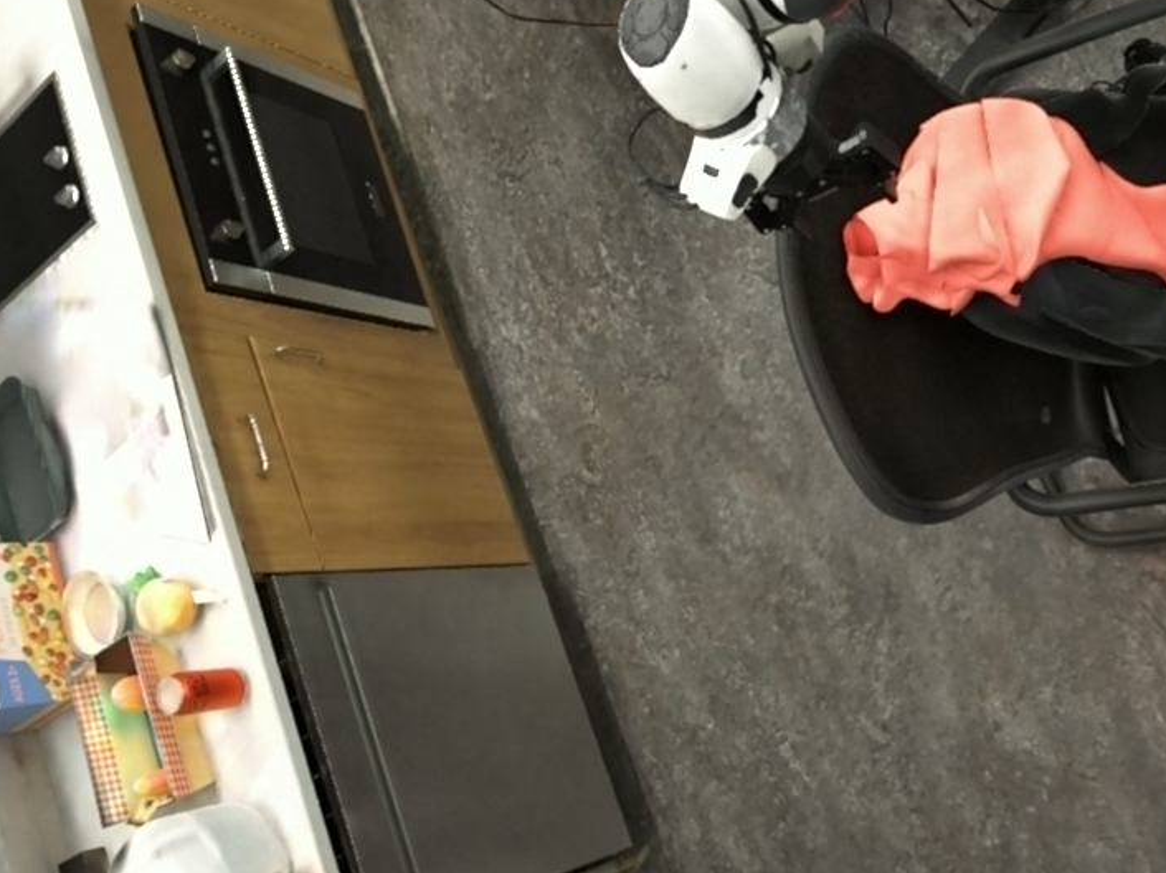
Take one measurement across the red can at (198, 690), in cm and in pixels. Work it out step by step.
Physical size ≈ 12.9 cm
Opposite edges: (157, 697), (245, 684)
Size in pixels = √((245 − 157)² + (697 − 684)²) = 89 px
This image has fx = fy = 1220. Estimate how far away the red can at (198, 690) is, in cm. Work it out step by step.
Depth = focal length × physical size / size in pixels = 1220 × 12.9 / 89 = 176.8 cm
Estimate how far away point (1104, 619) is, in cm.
201.7
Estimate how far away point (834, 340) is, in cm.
128.3
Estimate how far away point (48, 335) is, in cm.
216.8
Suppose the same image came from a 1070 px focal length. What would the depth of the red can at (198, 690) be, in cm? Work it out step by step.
Depth = focal length × physical size / size in pixels = 1070 × 12.9 / 89 = 155.1 cm
